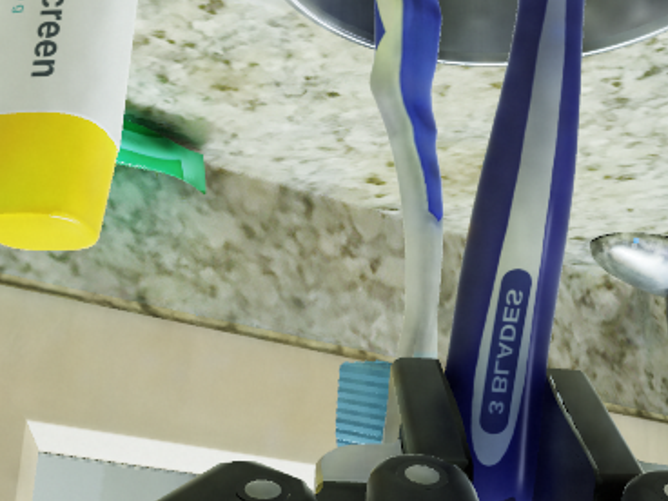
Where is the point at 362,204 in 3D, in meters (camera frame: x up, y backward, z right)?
(0.023, -0.557, 0.014)

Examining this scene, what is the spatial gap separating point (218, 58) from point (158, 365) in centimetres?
13.8

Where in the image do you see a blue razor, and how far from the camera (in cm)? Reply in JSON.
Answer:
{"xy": [498, 294], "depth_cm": 15.3}

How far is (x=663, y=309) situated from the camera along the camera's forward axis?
66.7 cm

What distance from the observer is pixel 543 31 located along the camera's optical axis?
0.477ft

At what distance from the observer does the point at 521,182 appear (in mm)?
148

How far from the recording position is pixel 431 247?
0.184m

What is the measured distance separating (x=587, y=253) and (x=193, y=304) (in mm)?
236

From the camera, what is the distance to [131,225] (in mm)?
485

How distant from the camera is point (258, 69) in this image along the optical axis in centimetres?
43.0

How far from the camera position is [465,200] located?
0.547 meters

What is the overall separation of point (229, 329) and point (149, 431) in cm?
6.3

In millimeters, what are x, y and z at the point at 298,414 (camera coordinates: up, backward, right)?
(-77, -506, -17)

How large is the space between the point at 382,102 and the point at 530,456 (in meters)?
0.064

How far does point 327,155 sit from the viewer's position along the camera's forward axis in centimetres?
50.2
